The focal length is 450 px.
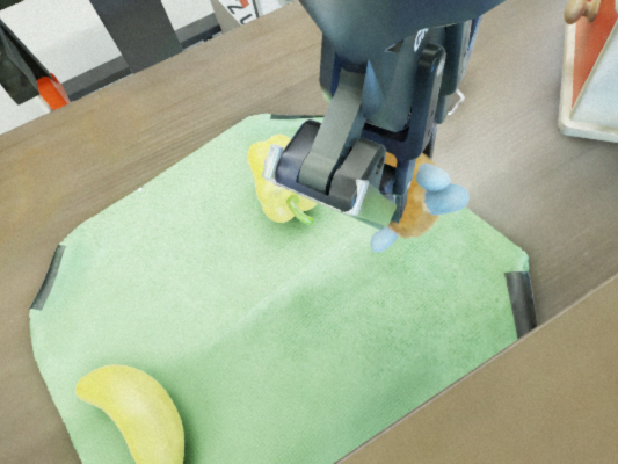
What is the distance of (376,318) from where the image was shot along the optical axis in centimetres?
29.0

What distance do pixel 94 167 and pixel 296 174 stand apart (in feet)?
1.046

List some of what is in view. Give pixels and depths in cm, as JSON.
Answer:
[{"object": "yellow banana", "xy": [106, 388], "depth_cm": 26.3}, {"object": "plush toy", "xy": [437, 195], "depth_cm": 20.5}]

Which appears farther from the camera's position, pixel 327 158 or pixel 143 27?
pixel 143 27

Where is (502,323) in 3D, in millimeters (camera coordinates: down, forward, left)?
(58, 279, -123)

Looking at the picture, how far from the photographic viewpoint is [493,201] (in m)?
0.326

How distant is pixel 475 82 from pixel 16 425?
0.427m

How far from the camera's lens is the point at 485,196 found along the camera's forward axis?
32.8cm

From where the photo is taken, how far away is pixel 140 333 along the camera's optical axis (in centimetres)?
30.7

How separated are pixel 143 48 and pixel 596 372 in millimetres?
616

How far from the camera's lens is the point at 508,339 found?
27.3 cm

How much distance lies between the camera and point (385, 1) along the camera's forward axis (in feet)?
0.332

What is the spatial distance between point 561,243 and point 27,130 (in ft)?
1.519

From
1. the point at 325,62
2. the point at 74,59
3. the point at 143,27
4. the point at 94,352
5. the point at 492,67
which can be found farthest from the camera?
the point at 74,59

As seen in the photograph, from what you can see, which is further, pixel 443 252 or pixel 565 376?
pixel 443 252

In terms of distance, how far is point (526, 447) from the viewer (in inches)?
5.42

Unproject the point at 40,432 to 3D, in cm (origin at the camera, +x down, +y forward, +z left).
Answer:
(12.6, 28.9, 16.9)

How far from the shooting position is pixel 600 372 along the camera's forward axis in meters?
0.145
